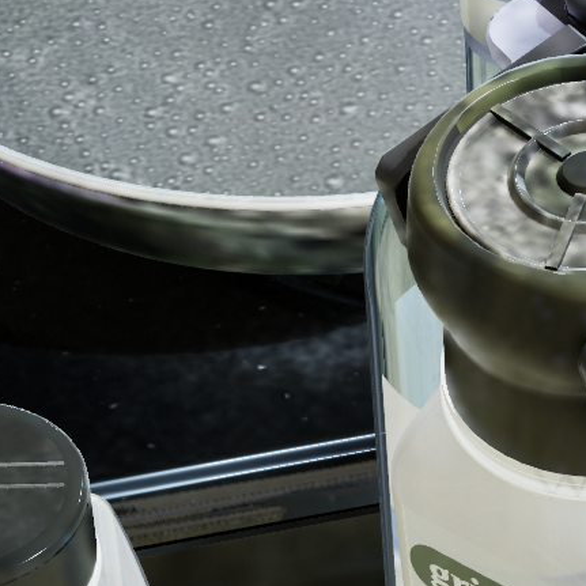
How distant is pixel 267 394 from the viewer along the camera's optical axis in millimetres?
999

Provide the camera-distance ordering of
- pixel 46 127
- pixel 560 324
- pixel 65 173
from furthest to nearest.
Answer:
1. pixel 46 127
2. pixel 65 173
3. pixel 560 324

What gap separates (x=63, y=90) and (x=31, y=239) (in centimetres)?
4.7

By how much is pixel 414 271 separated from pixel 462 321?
1.2 cm

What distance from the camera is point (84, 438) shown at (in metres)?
0.991

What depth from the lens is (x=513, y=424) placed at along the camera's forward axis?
0.582 m

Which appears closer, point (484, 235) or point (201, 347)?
point (484, 235)

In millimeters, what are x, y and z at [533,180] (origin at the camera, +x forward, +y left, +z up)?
(575, -34, 16)

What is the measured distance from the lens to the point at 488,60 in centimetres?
76.5

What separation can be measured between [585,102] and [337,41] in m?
0.497

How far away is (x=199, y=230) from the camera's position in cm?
98.5

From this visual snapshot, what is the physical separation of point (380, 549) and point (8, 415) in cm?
17.3

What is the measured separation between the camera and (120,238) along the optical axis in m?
1.003

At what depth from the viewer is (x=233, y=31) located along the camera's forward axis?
108.7 centimetres

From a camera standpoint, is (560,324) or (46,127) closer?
(560,324)

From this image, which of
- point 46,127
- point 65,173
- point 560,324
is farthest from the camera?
point 46,127

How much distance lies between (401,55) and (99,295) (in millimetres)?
110

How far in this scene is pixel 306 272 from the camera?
1000 millimetres

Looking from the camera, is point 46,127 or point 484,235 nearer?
point 484,235

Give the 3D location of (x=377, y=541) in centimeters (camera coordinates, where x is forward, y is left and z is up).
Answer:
(97.0, -2.0, -6.0)

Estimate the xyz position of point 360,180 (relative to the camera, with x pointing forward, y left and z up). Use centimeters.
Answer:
(103.7, -1.7, 2.9)

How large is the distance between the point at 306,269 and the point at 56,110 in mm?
105

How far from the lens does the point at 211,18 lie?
109.3 centimetres
